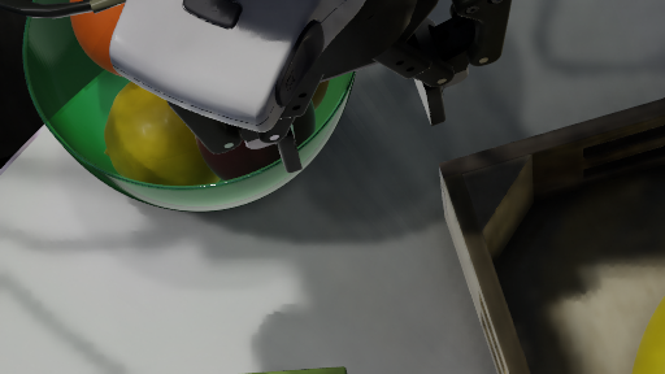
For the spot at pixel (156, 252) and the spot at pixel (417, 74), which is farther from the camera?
the spot at pixel (156, 252)
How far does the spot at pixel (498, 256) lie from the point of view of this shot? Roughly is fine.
4 feet
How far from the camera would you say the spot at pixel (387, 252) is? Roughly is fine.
4 feet
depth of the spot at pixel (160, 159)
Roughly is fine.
4 feet
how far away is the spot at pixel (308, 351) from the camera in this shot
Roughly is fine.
4 feet
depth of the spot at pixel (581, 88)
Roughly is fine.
4 feet
